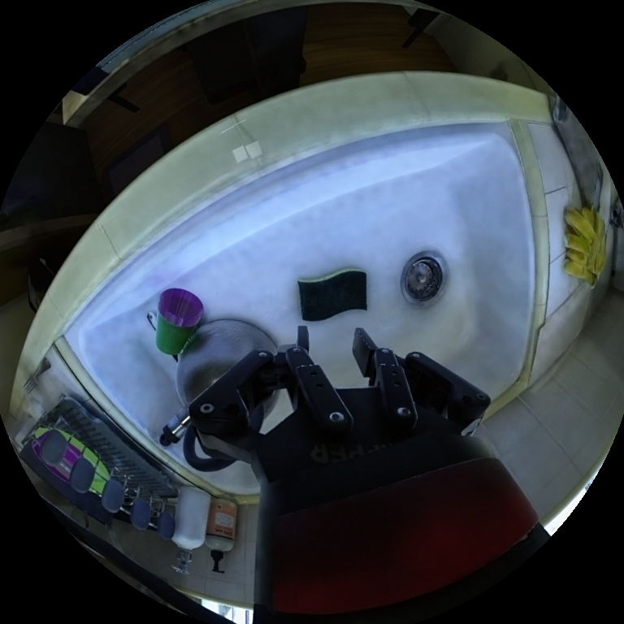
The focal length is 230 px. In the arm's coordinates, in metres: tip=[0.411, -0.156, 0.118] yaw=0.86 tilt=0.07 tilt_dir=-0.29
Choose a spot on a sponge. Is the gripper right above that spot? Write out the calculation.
Sponge: at (318, 302)
Where the gripper would land: (309, 273)
Gap right in the picture ≈ 0.017 m
Gap up in the picture ≈ -0.042 m
Picture right, in the arm's axes = (cos(yaw), sin(yaw)) = (cos(0.86), sin(0.86)) = (0.652, 0.758)
Picture up, in the arm's axes = (-sin(yaw), cos(yaw)) = (-0.758, 0.652)
Move = gap right · picture right + gap up · picture up = 0.017 · (0.652, 0.758) + (-0.042) · (-0.758, 0.652) = (0.043, -0.014) m
Target = tip + move = (0.411, -0.156) + (0.043, -0.014) = (0.454, -0.170) m
Distance to move = √(0.043² + (-0.014)²) = 0.045 m
Lined up (within 0.02 m)? 0.045 ≥ 0.02, so no
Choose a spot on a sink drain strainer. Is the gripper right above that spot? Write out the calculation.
Sink drain strainer: at (423, 278)
Where the gripper would land: (309, 273)
Gap right in the picture ≈ 0.224 m
Gap up in the picture ≈ 0.007 m (as if seen from straight overhead; perspective puts the point's pixel below the landing spot)
Picture right, in the arm's axes = (cos(yaw), sin(yaw)) = (cos(0.86), sin(0.86)) = (0.652, 0.758)
Picture up, in the arm's axes = (-sin(yaw), cos(yaw)) = (-0.758, 0.652)
Move = gap right · picture right + gap up · picture up = 0.224 · (0.652, 0.758) + 0.007 · (-0.758, 0.652) = (0.141, 0.174) m
Target = tip + move = (0.411, -0.156) + (0.141, 0.174) = (0.552, 0.018) m
Distance to move = √(0.141² + 0.174²) = 0.224 m
Lined up (within 0.02 m)? 0.224 ≥ 0.02, so no
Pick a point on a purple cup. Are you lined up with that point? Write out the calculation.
Purple cup: at (189, 308)
Where the gripper would land: (309, 273)
Gap right in the picture ≈ -0.212 m
Gap up in the picture ≈ -0.065 m
Picture right, in the arm's axes = (cos(yaw), sin(yaw)) = (cos(0.86), sin(0.86)) = (0.652, 0.758)
Picture up, in the arm's axes = (-sin(yaw), cos(yaw)) = (-0.758, 0.652)
Move = gap right · picture right + gap up · picture up = -0.212 · (0.652, 0.758) + (-0.065) · (-0.758, 0.652) = (-0.089, -0.203) m
Target = tip + move = (0.411, -0.156) + (-0.089, -0.203) = (0.322, -0.359) m
Distance to move = √((-0.089)² + (-0.203)²) = 0.222 m
Lined up (within 0.02 m)? 0.222 ≥ 0.02, so no
